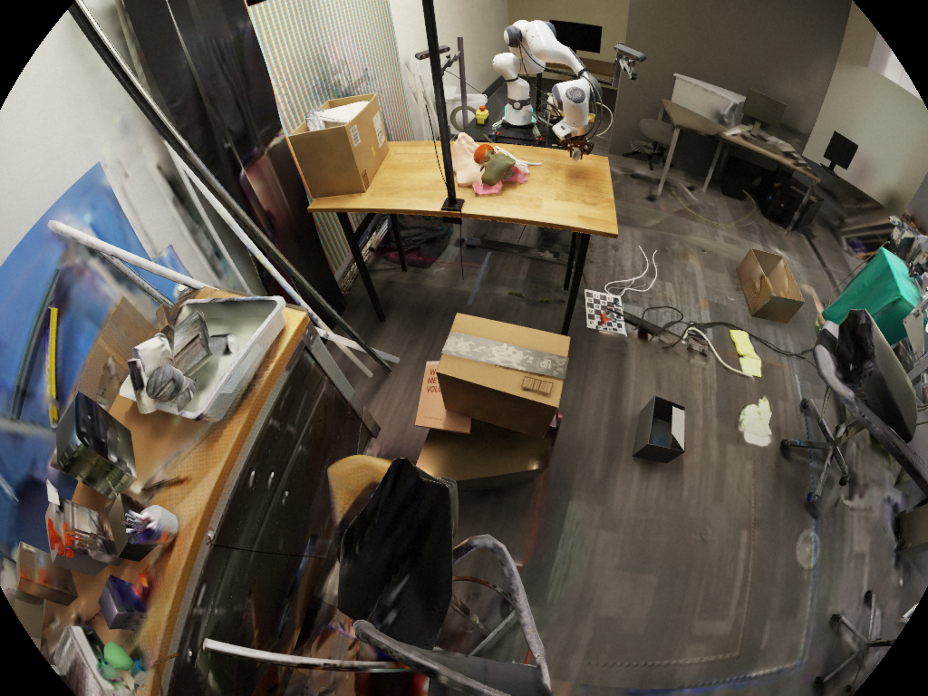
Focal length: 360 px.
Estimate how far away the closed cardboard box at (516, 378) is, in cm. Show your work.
True size ≈ 32.7 cm
Edges: (439, 361), (561, 388)
Size in the image = √((561 − 439)² + (388 − 361)²) = 125 px
Depth = focal length × true size / size in the image = 360 × 32.7 / 125 = 94.2 cm
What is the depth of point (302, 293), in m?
1.73
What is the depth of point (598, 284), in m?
2.13
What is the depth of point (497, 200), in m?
1.22
